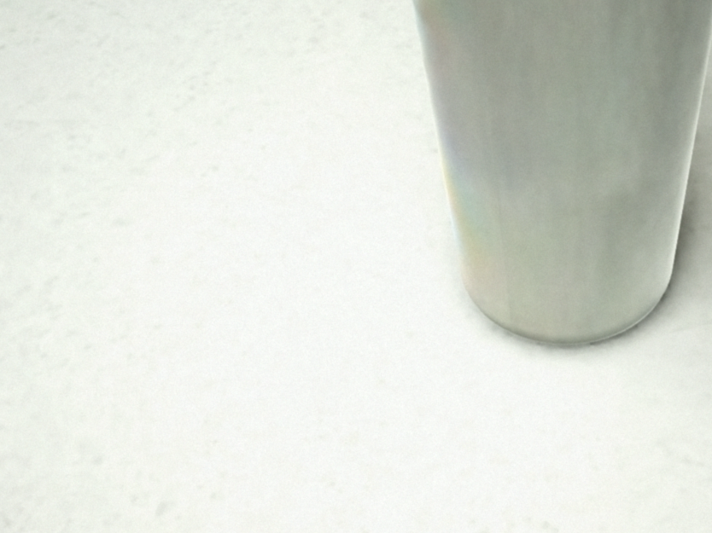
**Question:** Which of the point at (405, 493) and the point at (463, 12) is at the front, depth-wise?
**Answer:** the point at (463, 12)

**Question:** How far back from the lens is the grey shaker bottle @ (587, 27), in inches?
**Answer:** 11.7 inches

**Question:** Which of the point at (318, 204) or the point at (677, 54) is the shorter distance from the camera?
**Answer:** the point at (677, 54)

**Question:** What depth does the camera see the point at (166, 349) at, in inches?
**Answer:** 16.7 inches

**Question:** Let me check the distance from the grey shaker bottle @ (587, 27) to the point at (677, 54). Measure in inches.
**Answer:** 1.2 inches

**Question:** how far away is the point at (12, 435) from the camera in this shot
Measure in inches.
**Answer:** 16.2 inches

